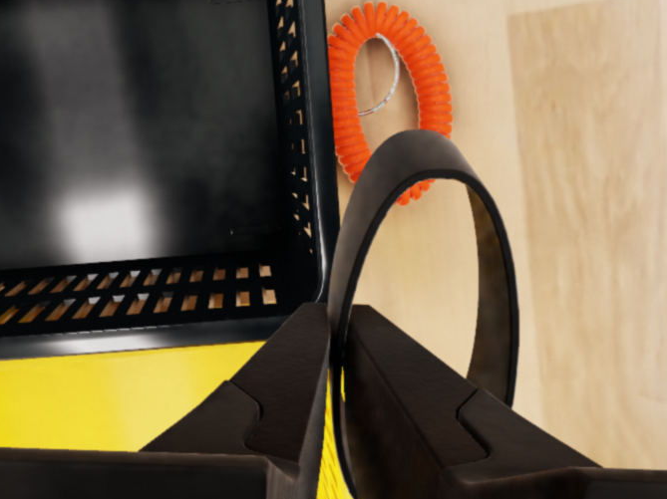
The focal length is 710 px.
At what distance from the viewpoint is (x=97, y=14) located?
21.5cm

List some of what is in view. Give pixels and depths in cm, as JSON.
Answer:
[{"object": "dark ring", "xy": [382, 186], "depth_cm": 9.5}, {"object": "black basket", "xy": [55, 185], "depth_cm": 22.2}, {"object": "orange red ring", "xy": [347, 142], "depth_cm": 21.9}]

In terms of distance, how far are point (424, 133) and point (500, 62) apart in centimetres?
13.5

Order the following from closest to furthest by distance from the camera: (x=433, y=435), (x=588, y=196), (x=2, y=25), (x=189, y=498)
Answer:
(x=189, y=498) → (x=433, y=435) → (x=2, y=25) → (x=588, y=196)

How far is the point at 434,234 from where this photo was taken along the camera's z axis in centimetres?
23.7

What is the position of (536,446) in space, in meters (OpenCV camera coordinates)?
(0.019, 0.018, 0.068)

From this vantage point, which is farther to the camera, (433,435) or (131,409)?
(131,409)

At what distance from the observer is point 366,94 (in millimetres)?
227

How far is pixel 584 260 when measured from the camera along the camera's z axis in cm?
24.1

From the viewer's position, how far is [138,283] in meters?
0.206

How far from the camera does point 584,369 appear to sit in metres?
0.249

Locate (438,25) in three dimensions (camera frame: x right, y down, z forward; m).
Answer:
(0.032, -0.070, 0.224)

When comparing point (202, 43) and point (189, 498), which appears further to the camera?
point (202, 43)

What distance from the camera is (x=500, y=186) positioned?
0.772 ft

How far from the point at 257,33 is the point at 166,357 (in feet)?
0.362

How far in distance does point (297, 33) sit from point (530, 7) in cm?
9.2

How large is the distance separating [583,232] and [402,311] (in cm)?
6.4

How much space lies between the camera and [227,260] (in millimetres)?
222
